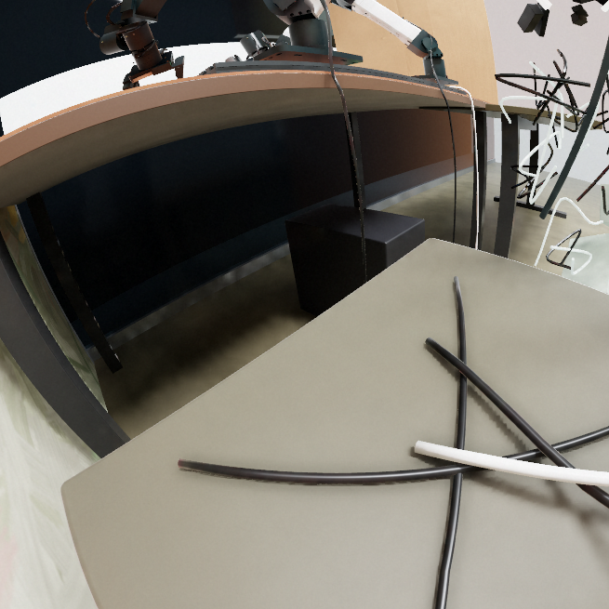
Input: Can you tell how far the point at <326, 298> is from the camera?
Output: 39.9 in
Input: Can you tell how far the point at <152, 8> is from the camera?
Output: 13.7 in
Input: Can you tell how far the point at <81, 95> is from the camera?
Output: 25.5 in
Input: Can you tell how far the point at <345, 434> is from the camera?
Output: 6.4 in
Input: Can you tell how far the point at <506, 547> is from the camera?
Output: 3.4 in
